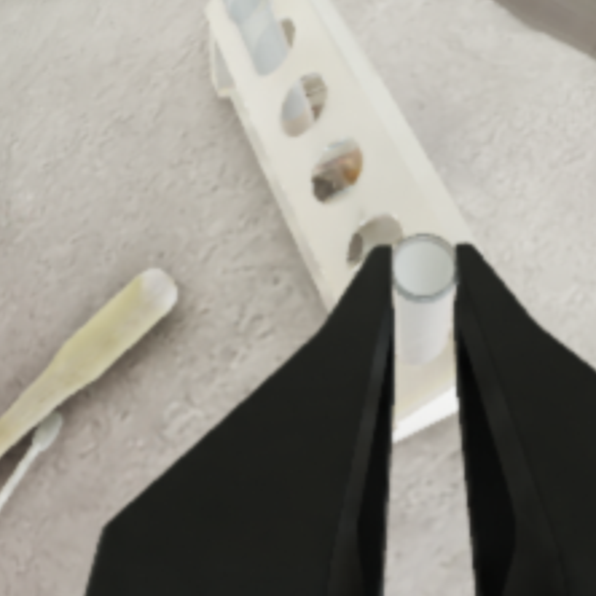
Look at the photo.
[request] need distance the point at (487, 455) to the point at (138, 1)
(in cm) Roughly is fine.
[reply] around 23 cm
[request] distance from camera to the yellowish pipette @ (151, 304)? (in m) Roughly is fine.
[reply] around 0.20 m
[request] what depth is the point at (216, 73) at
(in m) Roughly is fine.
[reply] around 0.22 m
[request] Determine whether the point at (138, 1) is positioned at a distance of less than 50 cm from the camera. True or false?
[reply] true
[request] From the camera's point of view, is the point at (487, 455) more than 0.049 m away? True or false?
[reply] true
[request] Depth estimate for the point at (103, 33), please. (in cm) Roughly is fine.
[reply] around 25 cm
